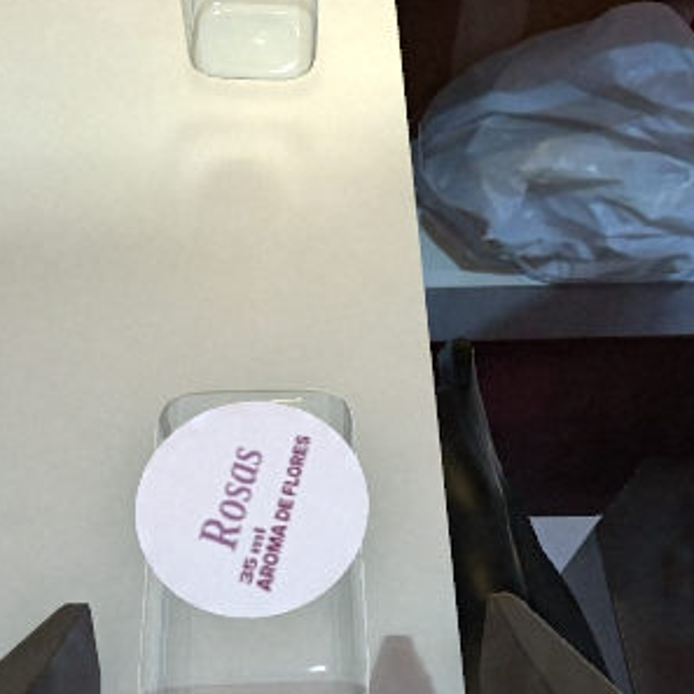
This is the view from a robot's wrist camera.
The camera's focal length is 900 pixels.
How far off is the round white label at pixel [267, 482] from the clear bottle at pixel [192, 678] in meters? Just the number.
0.026
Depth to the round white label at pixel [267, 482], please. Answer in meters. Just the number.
0.116
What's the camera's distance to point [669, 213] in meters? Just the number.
0.580
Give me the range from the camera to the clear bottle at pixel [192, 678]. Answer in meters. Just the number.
0.104
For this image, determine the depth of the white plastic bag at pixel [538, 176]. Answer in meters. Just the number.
0.576
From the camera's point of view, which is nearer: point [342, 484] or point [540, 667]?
point [540, 667]
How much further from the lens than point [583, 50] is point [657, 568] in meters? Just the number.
0.162
